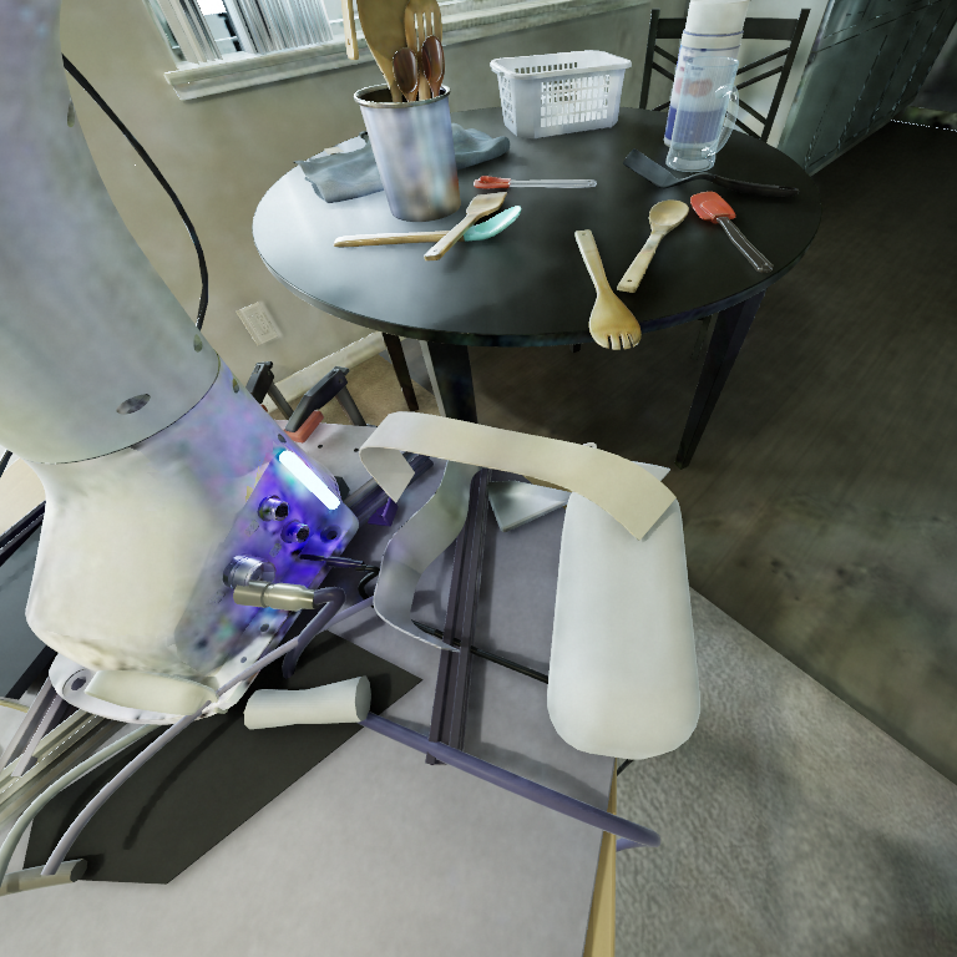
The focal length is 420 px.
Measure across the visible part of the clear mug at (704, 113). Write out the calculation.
Physical size ≈ 11.6 cm
Edges: (676, 108), (736, 120)
Apparent size = sqrt((736 - 676)^2 + (120 - 108)^2) = 61 px
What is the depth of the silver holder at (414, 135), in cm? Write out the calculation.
Physical size ≈ 12.8 cm
Edges: (374, 155), (454, 148)
Apparent size = sqrt((454 - 374)^2 + (155 - 148)^2) = 80 px
Depth = focal length * physical size / apparent size = 420 * 12.8 / 80 = 67.2 cm
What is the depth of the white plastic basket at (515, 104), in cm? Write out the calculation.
Physical size ≈ 27.7 cm
Edges: (501, 99), (621, 89)
Apparent size = sqrt((621 - 501)^2 + (99 - 89)^2) = 120 px
Depth = focal length * physical size / apparent size = 420 * 27.7 / 120 = 97.0 cm
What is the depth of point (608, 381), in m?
1.598
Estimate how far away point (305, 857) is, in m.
0.247
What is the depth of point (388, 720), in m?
0.279
